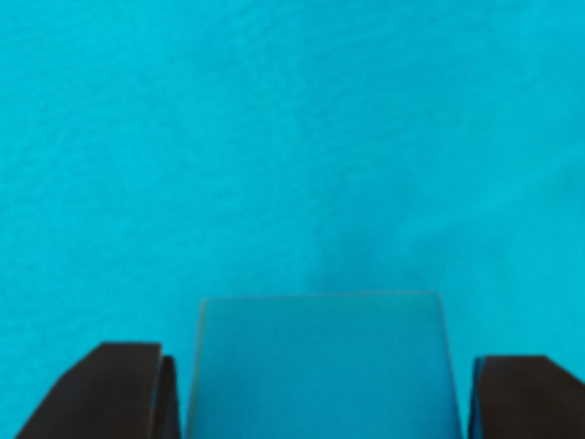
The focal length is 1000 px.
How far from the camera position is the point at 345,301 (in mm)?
124

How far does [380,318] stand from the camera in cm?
12.1

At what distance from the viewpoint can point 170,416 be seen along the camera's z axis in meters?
0.102

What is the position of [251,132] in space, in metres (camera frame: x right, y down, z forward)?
(-0.007, -0.015, 0.170)

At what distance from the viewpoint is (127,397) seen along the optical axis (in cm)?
9.9

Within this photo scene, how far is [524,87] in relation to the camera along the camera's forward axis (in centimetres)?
16.5

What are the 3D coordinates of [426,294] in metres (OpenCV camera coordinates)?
(0.017, 0.009, 0.124)

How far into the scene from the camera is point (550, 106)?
16.6 cm

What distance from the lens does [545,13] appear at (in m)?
0.161

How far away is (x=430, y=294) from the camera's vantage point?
0.124m

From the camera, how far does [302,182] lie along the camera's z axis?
171 mm
